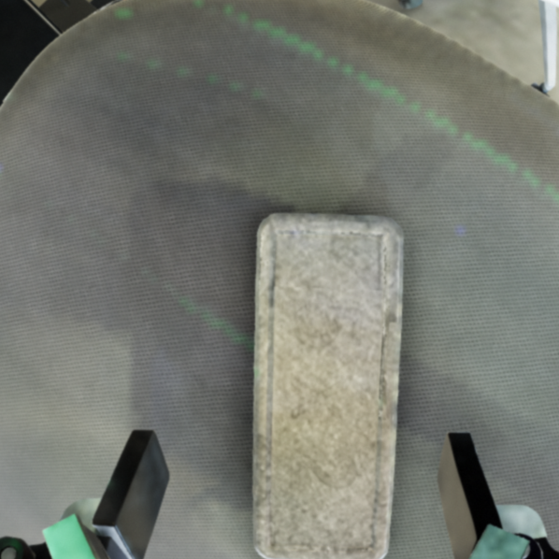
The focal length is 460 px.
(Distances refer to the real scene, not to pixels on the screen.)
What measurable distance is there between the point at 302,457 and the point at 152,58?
0.19m

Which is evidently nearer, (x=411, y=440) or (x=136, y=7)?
(x=411, y=440)

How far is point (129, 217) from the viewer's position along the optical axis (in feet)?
0.64

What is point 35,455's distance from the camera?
0.626 ft

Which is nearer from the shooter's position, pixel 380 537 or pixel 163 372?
pixel 380 537

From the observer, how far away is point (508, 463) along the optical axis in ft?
0.53

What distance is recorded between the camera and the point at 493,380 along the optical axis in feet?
0.56

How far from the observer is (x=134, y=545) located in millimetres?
102

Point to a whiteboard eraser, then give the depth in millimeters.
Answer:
(310, 432), 150 millimeters

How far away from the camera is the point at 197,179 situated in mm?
194

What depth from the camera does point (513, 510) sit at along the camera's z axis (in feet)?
0.30

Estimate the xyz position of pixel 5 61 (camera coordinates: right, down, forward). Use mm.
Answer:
(-238, -194, 317)

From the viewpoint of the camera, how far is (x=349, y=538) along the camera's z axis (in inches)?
5.69

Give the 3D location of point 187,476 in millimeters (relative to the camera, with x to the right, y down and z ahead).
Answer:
(-42, 84, 183)

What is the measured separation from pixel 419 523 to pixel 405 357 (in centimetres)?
7.2

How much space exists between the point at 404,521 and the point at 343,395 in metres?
0.07

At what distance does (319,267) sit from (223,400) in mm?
71
